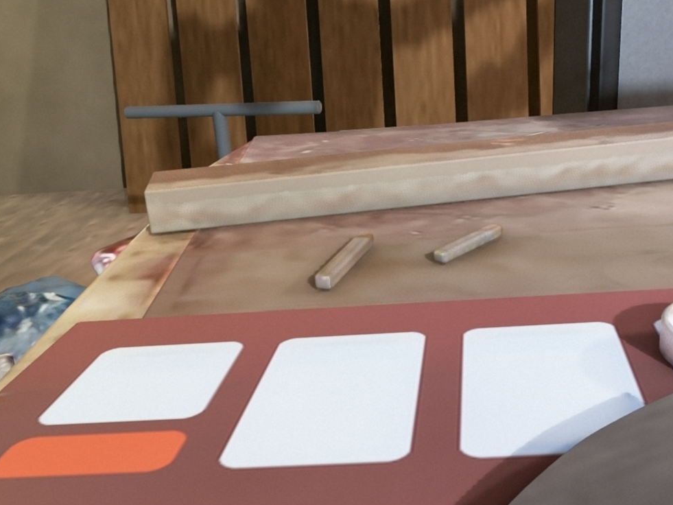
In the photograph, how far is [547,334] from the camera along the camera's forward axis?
227 mm

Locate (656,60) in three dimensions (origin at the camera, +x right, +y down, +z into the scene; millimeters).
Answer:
(315, -190, 739)

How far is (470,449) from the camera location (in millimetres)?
176

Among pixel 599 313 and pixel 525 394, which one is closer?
pixel 525 394

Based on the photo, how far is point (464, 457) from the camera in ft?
0.57

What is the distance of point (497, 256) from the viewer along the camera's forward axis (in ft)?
1.17

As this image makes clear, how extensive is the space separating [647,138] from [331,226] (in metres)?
0.20

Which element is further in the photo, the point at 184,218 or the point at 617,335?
the point at 184,218

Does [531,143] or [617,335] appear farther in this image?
[531,143]

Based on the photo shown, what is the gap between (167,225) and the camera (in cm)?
43.0

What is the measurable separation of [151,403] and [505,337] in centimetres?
10.5

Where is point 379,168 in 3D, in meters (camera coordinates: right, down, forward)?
(0.025, -0.048, 0.431)

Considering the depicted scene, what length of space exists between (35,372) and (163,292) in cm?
11.8

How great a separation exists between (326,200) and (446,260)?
107 mm

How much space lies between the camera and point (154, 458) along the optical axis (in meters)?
0.18

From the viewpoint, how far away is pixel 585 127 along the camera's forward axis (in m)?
0.61

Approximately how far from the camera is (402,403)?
0.20 meters

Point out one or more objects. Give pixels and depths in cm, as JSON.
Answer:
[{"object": "short rounded stick", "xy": [488, 232], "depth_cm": 37.1}, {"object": "short square stick", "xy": [344, 264], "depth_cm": 34.4}, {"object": "long brown wooden plank", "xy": [371, 182], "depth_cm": 43.3}]
